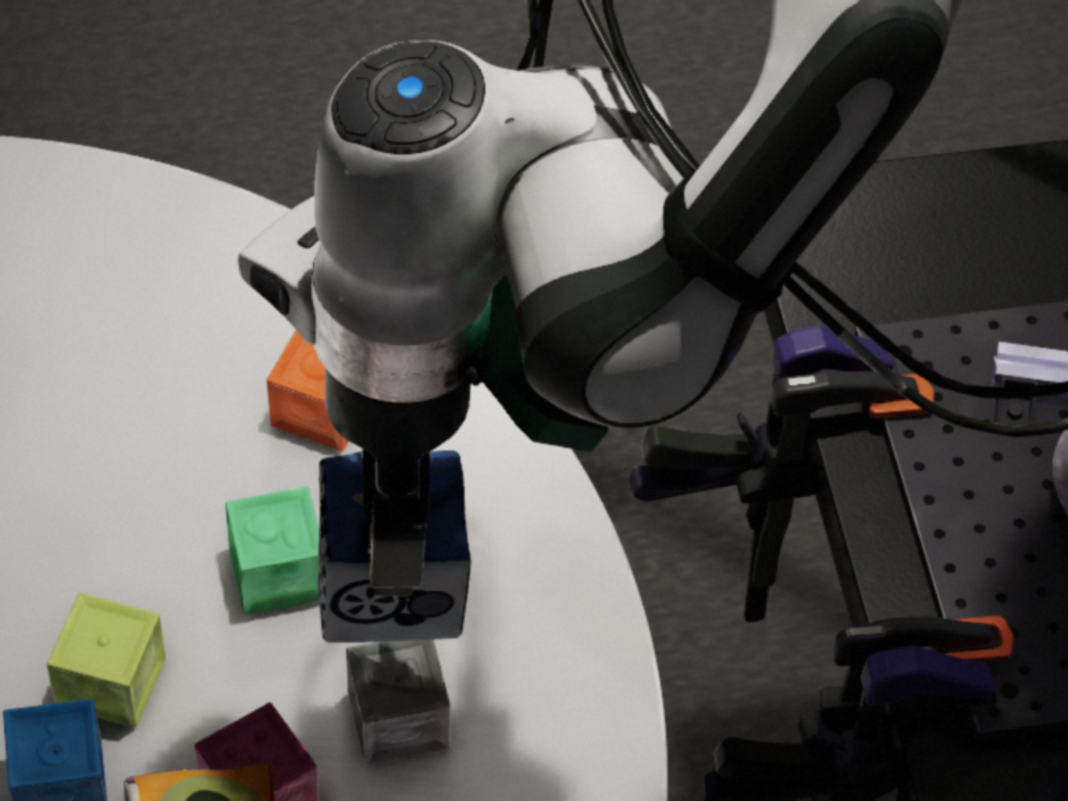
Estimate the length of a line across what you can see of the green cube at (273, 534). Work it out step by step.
Actual size ~ 7.4 cm
Endpoints: (265, 493), (287, 606)
Size in pixels = sqrt((287 - 265)**2 + (606 - 493)**2) = 115 px
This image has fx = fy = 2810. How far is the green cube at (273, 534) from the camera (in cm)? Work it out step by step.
Depth = focal length * actual size / size in pixels = 2810 * 7.4 / 115 = 180.8 cm
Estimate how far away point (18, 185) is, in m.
1.99
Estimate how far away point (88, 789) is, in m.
1.67
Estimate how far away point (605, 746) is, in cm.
173.8
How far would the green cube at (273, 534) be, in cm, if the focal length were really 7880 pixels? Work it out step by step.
Depth = focal length * actual size / size in pixels = 7880 * 7.4 / 115 = 507.1 cm
